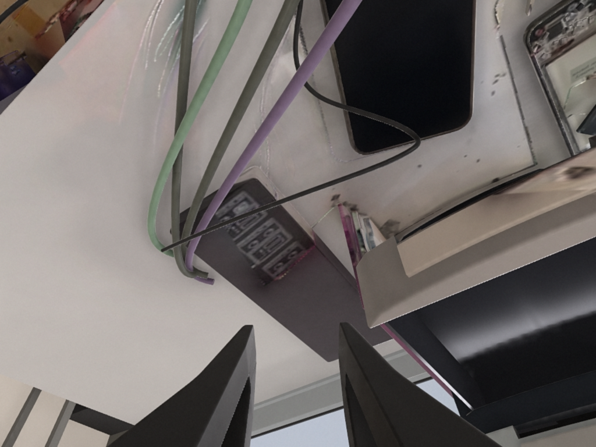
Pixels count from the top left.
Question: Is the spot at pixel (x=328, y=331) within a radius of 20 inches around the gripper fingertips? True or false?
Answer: True

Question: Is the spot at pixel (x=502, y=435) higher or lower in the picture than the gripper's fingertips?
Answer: Lower

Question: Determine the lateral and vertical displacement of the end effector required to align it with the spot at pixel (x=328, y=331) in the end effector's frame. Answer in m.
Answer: Right by 0.034 meters, down by 0.171 meters

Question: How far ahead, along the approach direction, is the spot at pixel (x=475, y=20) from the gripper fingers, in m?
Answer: 0.135 meters

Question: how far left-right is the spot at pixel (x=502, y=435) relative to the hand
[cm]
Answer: Right by 10.4 centimeters

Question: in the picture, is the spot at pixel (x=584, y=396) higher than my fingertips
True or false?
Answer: False

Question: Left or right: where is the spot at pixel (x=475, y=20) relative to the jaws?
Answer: Right

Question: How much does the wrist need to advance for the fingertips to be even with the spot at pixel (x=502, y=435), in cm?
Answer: 3.2 centimeters

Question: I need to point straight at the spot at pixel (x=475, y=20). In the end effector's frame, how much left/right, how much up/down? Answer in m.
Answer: Right by 0.099 meters, up by 0.099 meters

